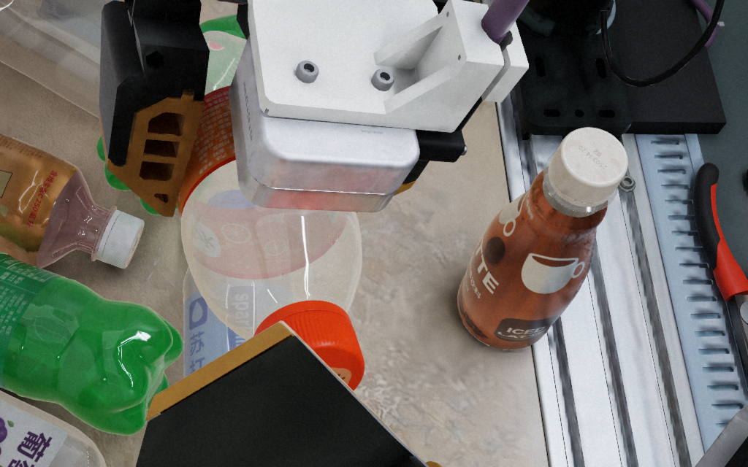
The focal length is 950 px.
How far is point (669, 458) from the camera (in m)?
0.517
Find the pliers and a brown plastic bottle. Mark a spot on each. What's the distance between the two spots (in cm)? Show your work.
Pliers: pixel (721, 264), depth ~ 56.2 cm
Brown plastic bottle: pixel (537, 279), depth ~ 45.6 cm
Gap across the image ~ 12.7 cm
Depth gap = 56.2 - 45.6 = 10.6 cm
Distance = sqrt(gap across the image**2 + depth gap**2) = sqrt(12.7**2 + 10.6**2) = 16.5 cm
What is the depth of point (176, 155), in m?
0.302
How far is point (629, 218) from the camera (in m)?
0.595
